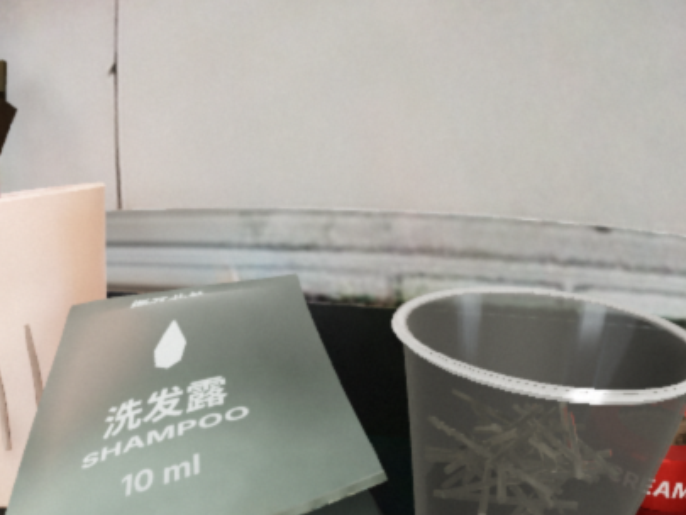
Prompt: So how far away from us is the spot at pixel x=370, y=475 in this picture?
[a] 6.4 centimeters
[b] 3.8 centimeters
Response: a

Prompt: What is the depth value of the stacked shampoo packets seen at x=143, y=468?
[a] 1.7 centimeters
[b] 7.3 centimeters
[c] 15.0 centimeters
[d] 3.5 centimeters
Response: b

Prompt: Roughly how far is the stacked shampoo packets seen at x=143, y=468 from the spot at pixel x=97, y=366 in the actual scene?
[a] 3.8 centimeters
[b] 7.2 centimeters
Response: a

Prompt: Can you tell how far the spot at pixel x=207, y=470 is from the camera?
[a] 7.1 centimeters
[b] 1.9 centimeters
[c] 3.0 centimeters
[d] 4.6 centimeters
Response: a

